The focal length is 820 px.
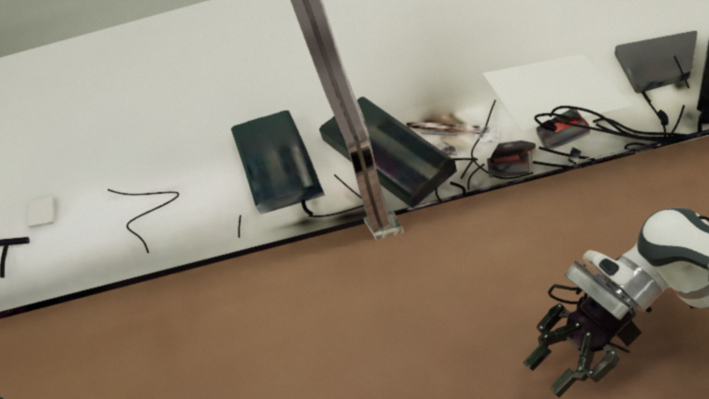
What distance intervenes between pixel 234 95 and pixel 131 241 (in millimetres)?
431

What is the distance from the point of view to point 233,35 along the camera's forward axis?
81.50 inches

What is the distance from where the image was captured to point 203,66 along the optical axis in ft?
6.69

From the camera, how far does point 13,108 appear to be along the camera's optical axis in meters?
2.08

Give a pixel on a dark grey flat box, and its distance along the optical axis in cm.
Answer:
(642, 67), 178.3 cm

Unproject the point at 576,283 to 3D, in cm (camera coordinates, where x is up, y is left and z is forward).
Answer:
(-13.6, -36.1, 132.8)

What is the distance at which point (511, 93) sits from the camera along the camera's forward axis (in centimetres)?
184.0

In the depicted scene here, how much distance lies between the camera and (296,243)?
1.74 m

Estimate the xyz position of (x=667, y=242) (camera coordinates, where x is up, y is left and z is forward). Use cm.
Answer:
(-6.3, -46.4, 121.1)

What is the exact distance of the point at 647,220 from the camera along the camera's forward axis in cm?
125.9

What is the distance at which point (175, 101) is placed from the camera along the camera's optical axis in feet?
6.56

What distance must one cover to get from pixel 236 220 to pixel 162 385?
1.266 feet

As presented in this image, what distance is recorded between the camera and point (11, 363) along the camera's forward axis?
1.74 meters

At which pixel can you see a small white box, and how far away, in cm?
(42, 211), 189.7 cm

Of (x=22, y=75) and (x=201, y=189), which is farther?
(x=22, y=75)

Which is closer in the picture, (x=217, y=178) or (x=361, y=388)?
(x=361, y=388)

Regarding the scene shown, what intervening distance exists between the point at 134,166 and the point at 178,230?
0.22 m

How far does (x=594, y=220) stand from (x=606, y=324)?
374 mm

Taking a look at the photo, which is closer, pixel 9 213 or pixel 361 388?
pixel 361 388
